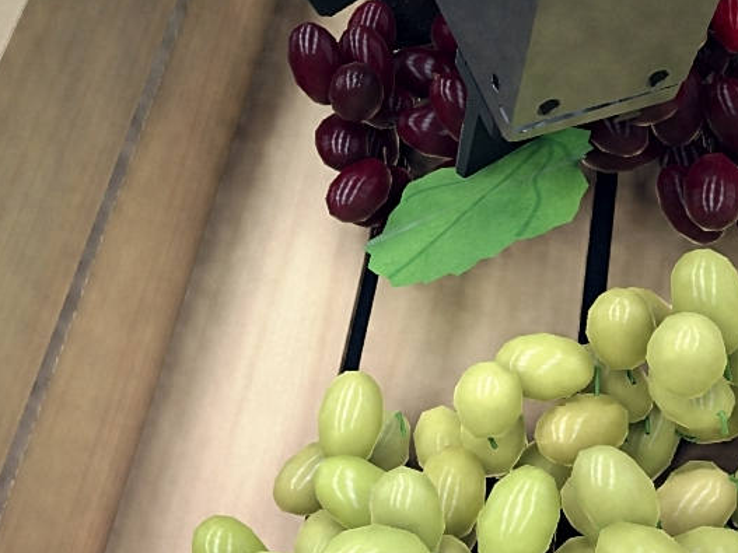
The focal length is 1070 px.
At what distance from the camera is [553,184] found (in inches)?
10.96

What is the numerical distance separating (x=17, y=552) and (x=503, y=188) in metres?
0.160

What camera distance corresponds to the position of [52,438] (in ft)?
0.951

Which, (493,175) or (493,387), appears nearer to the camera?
(493,387)

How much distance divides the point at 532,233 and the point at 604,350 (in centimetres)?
3.4

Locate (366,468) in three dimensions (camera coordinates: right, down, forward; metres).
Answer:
(-0.001, 0.049, 0.275)

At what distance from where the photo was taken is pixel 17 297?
0.265 metres

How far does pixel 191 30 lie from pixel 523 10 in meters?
0.169

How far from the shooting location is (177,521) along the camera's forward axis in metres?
0.326

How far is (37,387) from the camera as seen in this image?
0.286 m

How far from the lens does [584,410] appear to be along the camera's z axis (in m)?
0.267

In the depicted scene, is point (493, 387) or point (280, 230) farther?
point (280, 230)

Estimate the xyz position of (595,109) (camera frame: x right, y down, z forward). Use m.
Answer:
(0.051, -0.038, 0.241)

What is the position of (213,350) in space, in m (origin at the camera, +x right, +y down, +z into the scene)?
(-0.051, 0.024, 0.353)

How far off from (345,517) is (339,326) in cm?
8.8

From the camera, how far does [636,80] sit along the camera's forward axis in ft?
0.776

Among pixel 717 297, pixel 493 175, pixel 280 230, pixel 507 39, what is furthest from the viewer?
pixel 280 230

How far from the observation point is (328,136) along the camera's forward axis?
33.2 centimetres

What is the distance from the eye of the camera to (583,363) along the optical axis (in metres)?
0.267

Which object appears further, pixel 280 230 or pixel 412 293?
pixel 280 230

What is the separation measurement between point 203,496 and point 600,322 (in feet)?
0.453

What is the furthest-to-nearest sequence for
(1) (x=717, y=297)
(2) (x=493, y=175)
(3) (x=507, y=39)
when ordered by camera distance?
(2) (x=493, y=175) → (1) (x=717, y=297) → (3) (x=507, y=39)

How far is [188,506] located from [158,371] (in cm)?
4.7
